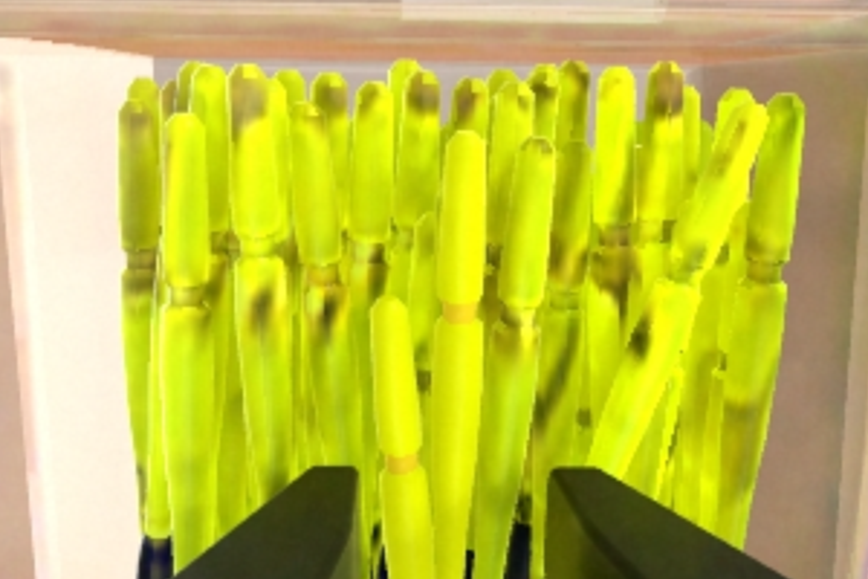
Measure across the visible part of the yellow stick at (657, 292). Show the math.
Physical size ≈ 1.3 cm
Endpoints: (584, 283), (734, 303)
Size in pixels = sqrt((734 - 584)^2 + (303 - 283)^2) = 151 px
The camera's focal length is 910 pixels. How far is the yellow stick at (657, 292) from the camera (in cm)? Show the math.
Distance from the camera = focal length * physical size / size in pixels = 910 * 1.3 / 151 = 7.8 cm
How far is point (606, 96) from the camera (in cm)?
7.9
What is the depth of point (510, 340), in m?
0.075
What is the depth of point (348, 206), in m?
0.081
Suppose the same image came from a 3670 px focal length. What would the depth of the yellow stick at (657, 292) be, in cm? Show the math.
Distance from the camera = focal length * physical size / size in pixels = 3670 * 1.3 / 151 = 31.6 cm
